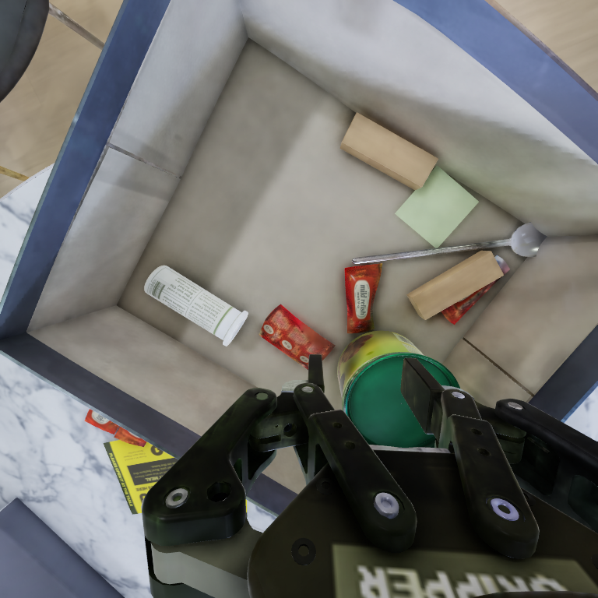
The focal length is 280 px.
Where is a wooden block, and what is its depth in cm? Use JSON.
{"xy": [415, 171], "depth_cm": 23.1}
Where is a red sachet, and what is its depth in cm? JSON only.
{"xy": [365, 286], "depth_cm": 25.7}
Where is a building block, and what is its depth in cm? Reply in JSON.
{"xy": [441, 295], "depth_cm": 25.0}
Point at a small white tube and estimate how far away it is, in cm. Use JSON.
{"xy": [160, 283], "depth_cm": 24.5}
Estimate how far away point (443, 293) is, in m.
0.250
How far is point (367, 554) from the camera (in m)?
0.058
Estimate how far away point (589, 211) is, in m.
0.189
